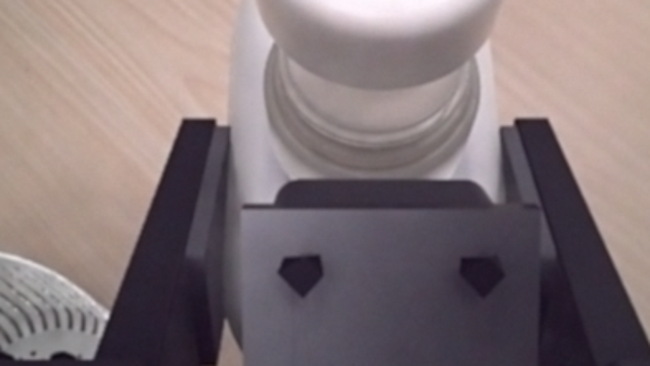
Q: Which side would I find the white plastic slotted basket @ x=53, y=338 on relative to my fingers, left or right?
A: left
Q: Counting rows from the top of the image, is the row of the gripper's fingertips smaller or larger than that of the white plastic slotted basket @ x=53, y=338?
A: smaller
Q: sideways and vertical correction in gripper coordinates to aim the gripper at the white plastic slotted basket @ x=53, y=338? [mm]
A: 144 millimeters left / 210 millimeters down
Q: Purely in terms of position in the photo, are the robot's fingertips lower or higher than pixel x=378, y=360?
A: higher
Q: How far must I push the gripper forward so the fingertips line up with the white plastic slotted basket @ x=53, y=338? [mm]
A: 143 millimeters
